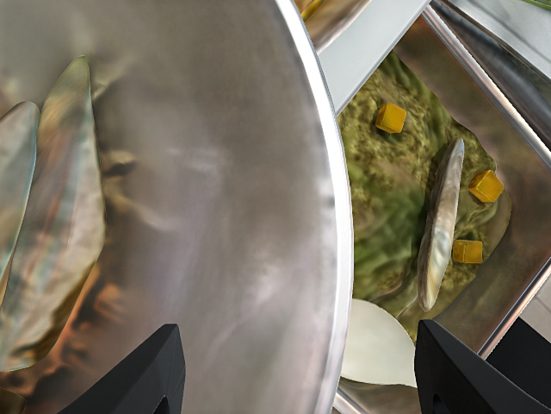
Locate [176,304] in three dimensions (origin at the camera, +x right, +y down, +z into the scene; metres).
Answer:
(-0.040, 0.039, 0.203)

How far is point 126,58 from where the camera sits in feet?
0.633

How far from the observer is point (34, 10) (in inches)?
7.56

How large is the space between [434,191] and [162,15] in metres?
0.266

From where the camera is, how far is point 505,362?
1.020 meters

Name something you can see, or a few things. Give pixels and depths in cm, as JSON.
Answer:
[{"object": "fish", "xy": [438, 229], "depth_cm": 35.0}]

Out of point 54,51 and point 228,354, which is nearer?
point 228,354

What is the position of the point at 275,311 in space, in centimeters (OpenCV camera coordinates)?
(0.0, 3.4, 16.2)

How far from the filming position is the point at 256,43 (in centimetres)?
14.7

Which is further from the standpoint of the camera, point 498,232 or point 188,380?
point 498,232

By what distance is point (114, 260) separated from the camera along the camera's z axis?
21.6 cm

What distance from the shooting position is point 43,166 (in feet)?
0.678

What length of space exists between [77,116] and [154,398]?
5.52 inches

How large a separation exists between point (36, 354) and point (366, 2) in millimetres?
197

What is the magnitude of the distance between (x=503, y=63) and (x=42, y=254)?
0.418m

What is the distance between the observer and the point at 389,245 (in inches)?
14.29

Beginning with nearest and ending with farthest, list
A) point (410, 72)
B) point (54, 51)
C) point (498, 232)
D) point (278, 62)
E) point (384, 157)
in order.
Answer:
point (278, 62) → point (54, 51) → point (384, 157) → point (410, 72) → point (498, 232)

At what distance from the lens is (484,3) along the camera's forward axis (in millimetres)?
444
